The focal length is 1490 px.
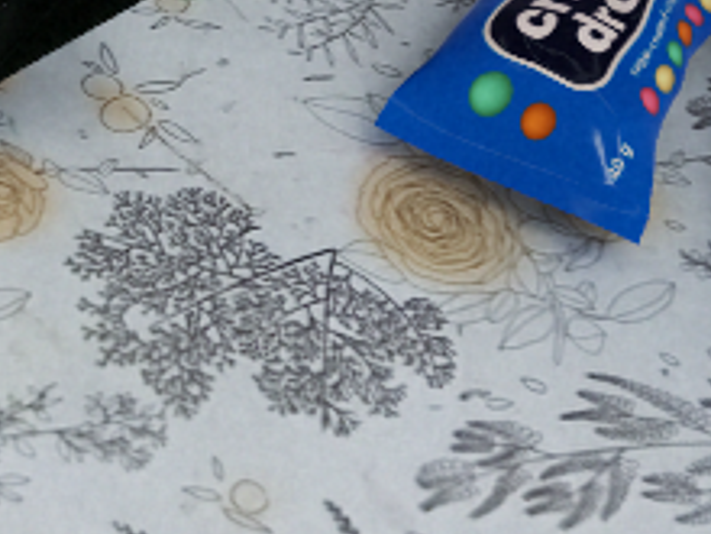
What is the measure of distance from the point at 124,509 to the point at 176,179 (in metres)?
0.086

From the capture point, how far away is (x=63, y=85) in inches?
13.96

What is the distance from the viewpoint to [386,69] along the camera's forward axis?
1.269 ft

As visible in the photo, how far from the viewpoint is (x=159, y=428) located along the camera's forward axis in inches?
12.04

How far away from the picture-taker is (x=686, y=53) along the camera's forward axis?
0.394 m

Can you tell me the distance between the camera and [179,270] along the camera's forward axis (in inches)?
13.03

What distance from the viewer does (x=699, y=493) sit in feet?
1.093

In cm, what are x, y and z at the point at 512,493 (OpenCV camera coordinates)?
(3.1, 4.6, 32.0)

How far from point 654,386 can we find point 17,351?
0.463ft

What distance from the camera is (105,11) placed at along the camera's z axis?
0.303m

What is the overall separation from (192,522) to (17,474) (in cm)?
3.6

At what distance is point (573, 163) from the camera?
36.2 cm

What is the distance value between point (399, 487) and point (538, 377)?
46 mm

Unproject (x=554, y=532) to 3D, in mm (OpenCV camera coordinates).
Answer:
(39, 53, 318)
